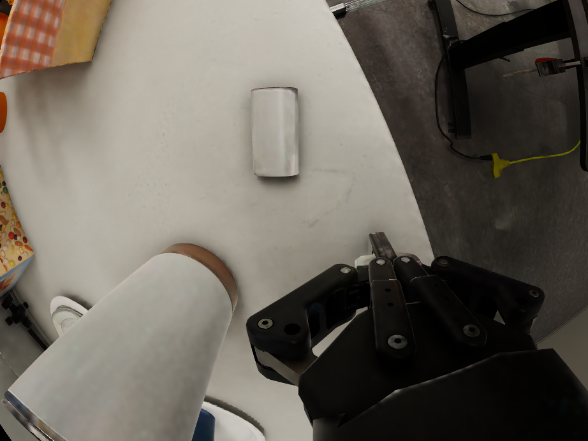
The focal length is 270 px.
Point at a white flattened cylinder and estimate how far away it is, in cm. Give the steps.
Pixel: (273, 122)
Edges: (251, 132), (298, 131)
Size in pixels = √((298 - 251)² + (132 - 131)²) = 47 px
True size ≈ 2.7 cm
Depth = focal length · true size / size in pixels = 270 · 2.7 / 47 = 15.5 cm
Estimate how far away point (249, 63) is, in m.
0.143
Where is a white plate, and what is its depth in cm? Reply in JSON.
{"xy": [231, 439], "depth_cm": 29.2}
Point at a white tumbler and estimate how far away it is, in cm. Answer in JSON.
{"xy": [154, 337], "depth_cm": 9.4}
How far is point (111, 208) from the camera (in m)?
0.173
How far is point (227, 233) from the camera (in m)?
0.180
